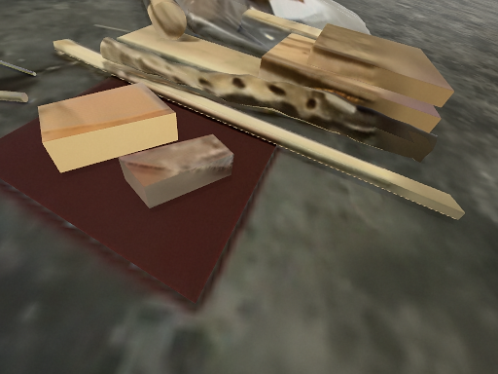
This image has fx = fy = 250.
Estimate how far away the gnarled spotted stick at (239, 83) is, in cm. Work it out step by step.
Real size ≈ 20.6 cm
Opposite edges: (102, 40), (434, 145)
Size in the image = √((434 - 102)² + (145 - 40)²) = 348 px
Distance = focal length × real size / size in the image = 250 × 20.6 / 348 = 14.8 cm
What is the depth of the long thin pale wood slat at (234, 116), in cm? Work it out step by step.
Real size ≈ 26.2 cm
Opposite edges: (53, 41), (463, 211)
Size in the image = √((463 - 53)² + (211 - 41)²) = 444 px
Distance = focal length × real size / size in the image = 250 × 26.2 / 444 = 14.8 cm
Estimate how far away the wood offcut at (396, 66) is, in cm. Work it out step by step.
Real size ≈ 8.5 cm
Opposite edges: (315, 40), (449, 84)
Size in the image = √((449 - 315)² + (84 - 40)²) = 141 px
Distance = focal length × real size / size in the image = 250 × 8.5 / 141 = 15.1 cm
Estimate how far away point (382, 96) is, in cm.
14.8
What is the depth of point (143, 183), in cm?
9.0
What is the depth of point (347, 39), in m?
0.18
